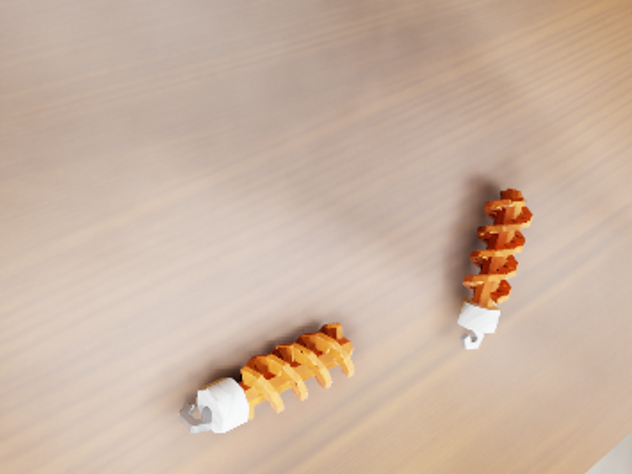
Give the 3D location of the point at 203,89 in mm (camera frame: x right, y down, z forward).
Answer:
(-37, -50, 334)

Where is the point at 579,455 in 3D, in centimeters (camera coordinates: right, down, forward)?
(16.4, 13.6, 57.0)

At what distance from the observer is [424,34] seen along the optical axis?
0.391 metres

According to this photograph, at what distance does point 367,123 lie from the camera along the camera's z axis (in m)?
0.384

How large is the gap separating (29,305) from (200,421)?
7.6 cm

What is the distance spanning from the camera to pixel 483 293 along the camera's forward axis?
0.439 m

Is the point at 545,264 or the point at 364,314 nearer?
the point at 364,314

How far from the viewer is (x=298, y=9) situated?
1.145ft

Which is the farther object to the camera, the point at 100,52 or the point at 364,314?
the point at 364,314

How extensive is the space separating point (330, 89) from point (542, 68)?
0.420ft

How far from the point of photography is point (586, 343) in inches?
21.17

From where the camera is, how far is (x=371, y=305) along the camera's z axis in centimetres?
41.5

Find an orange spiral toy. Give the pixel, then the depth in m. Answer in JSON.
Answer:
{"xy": [506, 209], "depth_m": 0.433}

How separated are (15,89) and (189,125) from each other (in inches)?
2.36

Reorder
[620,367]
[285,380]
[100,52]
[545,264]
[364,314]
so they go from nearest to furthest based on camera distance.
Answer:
1. [100,52]
2. [285,380]
3. [364,314]
4. [545,264]
5. [620,367]

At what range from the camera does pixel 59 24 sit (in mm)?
298

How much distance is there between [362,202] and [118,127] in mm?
114

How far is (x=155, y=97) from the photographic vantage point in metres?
0.323
